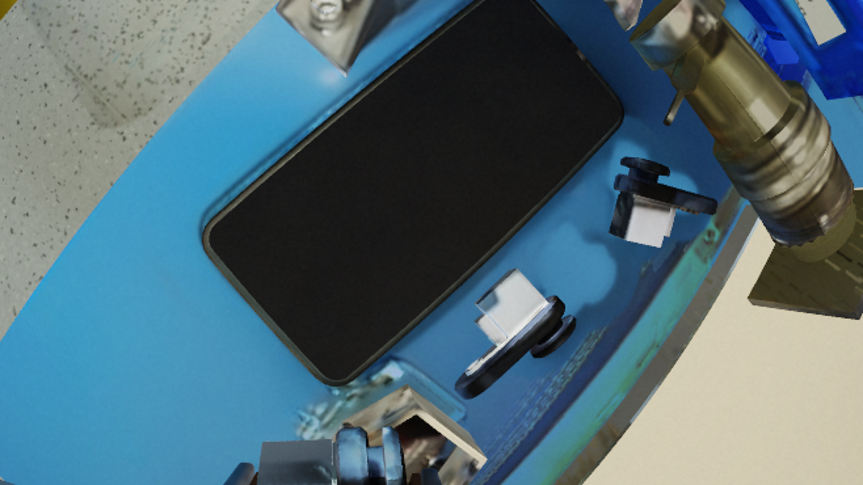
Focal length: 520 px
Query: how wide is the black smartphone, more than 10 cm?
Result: Nope.
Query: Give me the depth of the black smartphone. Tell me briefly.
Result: It's 18.4 cm away.
